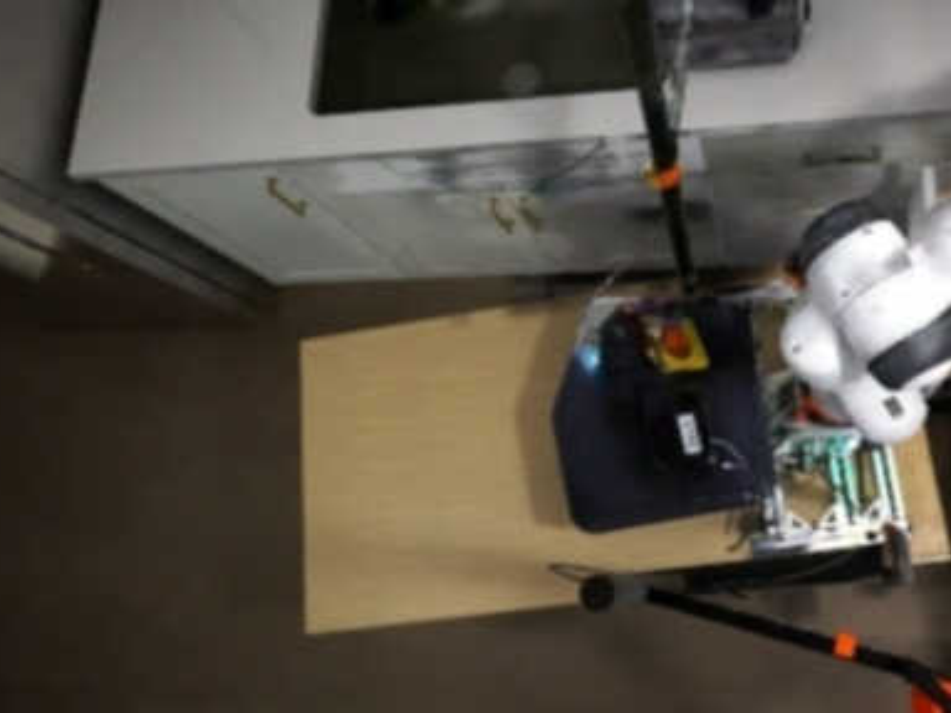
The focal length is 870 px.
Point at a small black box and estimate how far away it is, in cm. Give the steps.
Location: (667, 412)
Edge pixels: (672, 389), (685, 469)
Span in the image = sqrt((685 - 672)^2 + (469 - 389)^2) = 81 px
True span ≈ 13.4 cm
Depth = focal length * true span / span in the image = 870 * 13.4 / 81 = 143.9 cm
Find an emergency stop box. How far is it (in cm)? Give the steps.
Location: (667, 337)
Edge pixels: (664, 317), (688, 373)
Span in the image = sqrt((688 - 664)^2 + (373 - 317)^2) = 61 px
True span ≈ 10.3 cm
Depth = focal length * true span / span in the image = 870 * 10.3 / 61 = 146.9 cm
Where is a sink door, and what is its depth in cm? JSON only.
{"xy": [501, 241], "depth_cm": 225.6}
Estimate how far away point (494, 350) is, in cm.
177.3
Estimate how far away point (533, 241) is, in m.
2.241
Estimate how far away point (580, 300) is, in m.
1.767
